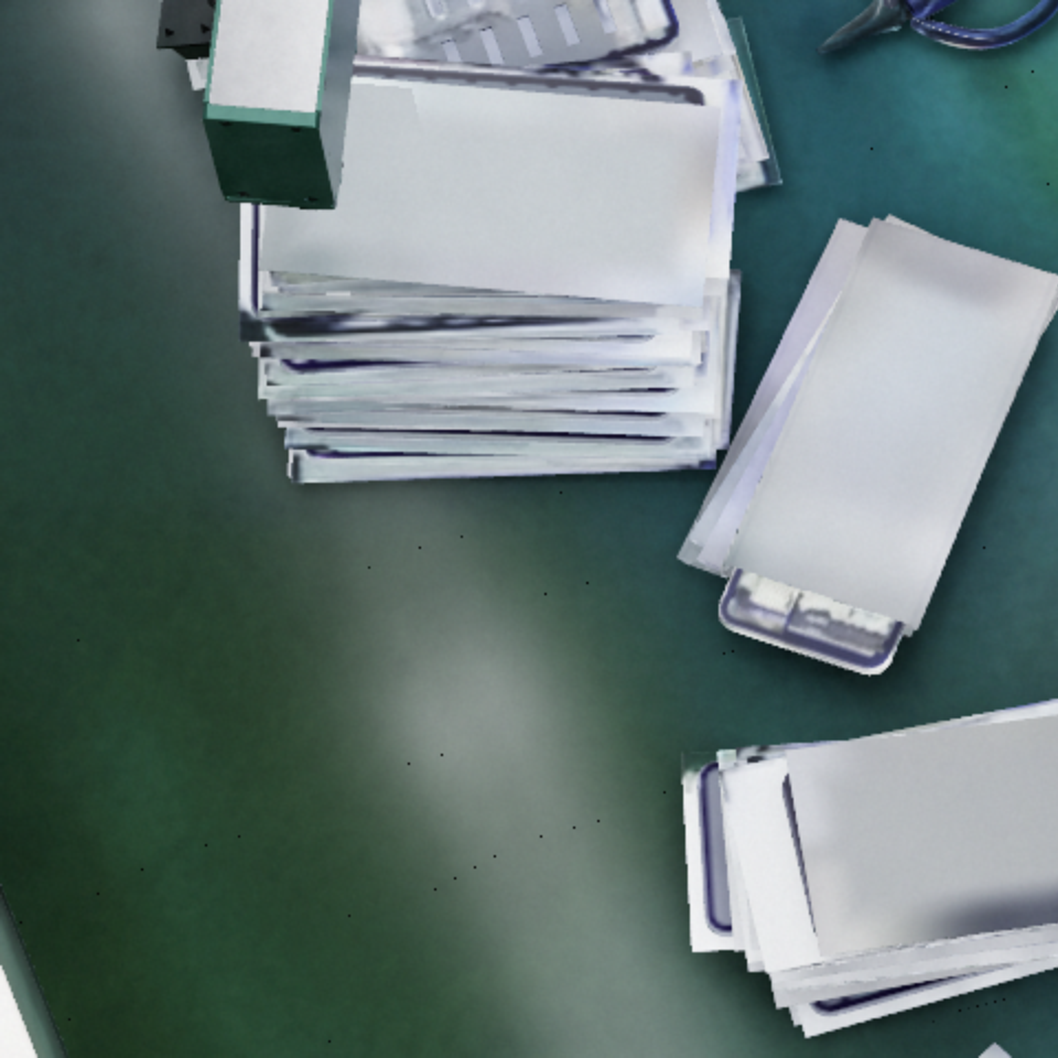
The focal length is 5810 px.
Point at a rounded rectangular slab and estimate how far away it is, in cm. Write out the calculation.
Location: (776, 602)
Endpoints: (722, 595), (894, 652)
Size in pixels = sqrt((894 - 722)^2 + (652 - 595)^2) = 181 px
Real size: about 7.7 cm
Distance from the camera = focal length * real size / size in pixels = 5810 * 7.7 / 181 = 247.2 cm
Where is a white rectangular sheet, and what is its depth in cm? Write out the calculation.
Location: (891, 452)
Endpoints: (802, 384), (987, 460)
Size in pixels = sqrt((987 - 802)^2 + (460 - 384)^2) = 200 px
Real size: about 8.6 cm
Distance from the camera = focal length * real size / size in pixels = 5810 * 8.6 / 200 = 249.8 cm
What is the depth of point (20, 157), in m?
2.576
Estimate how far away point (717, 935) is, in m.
2.359
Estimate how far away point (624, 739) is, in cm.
244.0
